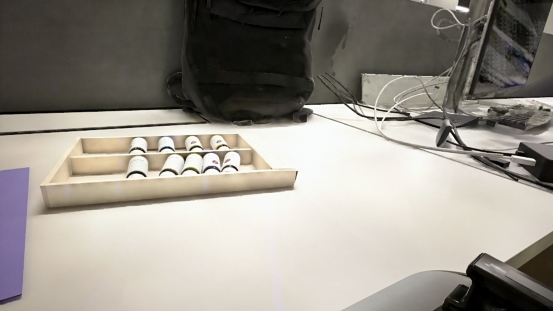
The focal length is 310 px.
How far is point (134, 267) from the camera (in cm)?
24.6
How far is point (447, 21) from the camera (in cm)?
136.5
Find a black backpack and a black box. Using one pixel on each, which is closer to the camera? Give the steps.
Black backpack: at (262, 65), depth: about 75.3 cm
Black box: at (546, 172), depth: about 50.4 cm
Compare the depths: 50.4 < 75.3
Answer: black box
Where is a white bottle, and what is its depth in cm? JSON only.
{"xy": [175, 163], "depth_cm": 39.4}
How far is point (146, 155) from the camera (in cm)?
41.9
